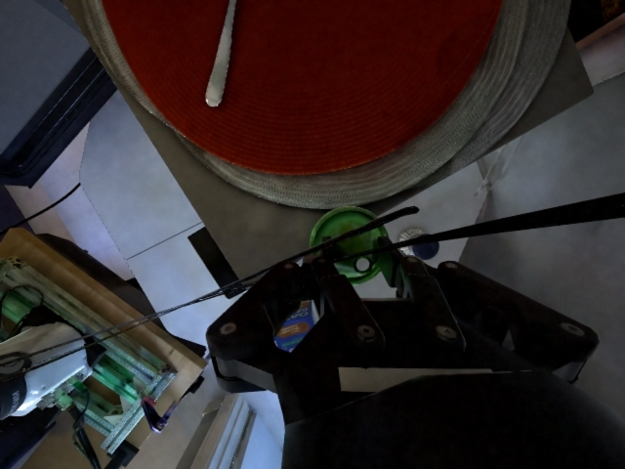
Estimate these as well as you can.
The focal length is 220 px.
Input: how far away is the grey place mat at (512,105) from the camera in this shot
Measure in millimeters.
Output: 229 millimeters
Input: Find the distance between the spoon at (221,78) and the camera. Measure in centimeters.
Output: 21.3 centimeters
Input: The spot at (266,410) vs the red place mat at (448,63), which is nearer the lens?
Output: The red place mat at (448,63)
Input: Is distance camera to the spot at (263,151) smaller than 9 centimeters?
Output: No
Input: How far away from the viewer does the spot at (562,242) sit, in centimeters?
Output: 42.5 centimeters
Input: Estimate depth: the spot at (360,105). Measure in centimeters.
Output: 21.3 centimeters
